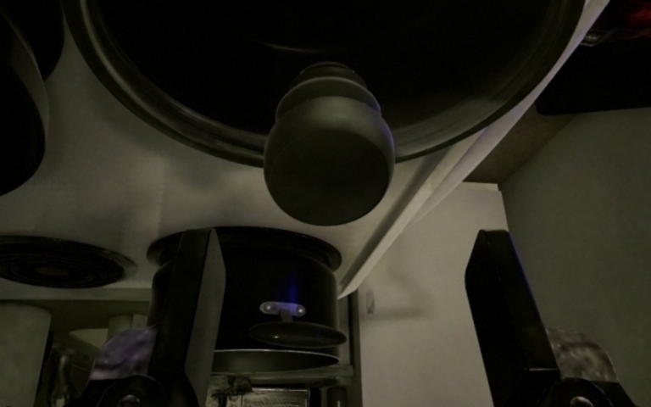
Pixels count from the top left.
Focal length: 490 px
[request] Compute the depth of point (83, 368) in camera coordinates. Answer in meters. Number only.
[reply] 1.510
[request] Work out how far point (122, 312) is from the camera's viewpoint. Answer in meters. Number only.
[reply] 0.808
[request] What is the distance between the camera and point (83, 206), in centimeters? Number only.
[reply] 44.7
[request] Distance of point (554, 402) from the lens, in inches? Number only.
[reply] 3.3
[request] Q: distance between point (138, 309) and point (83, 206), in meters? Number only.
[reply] 0.396
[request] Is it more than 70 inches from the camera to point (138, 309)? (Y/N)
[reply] N
